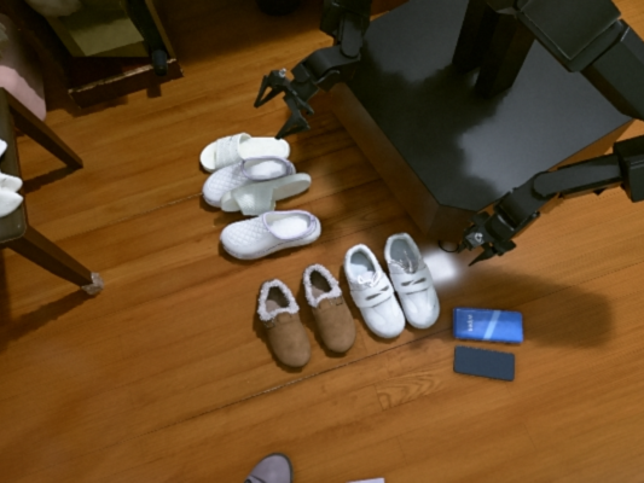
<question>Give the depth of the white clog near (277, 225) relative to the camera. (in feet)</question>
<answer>4.7 feet</answer>
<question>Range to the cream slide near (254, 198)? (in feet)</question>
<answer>4.6 feet</answer>
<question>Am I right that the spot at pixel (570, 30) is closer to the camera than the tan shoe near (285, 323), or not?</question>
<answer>yes</answer>
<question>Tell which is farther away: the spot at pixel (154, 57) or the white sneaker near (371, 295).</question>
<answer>the spot at pixel (154, 57)</answer>
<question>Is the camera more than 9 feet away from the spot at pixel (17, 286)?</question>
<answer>no</answer>
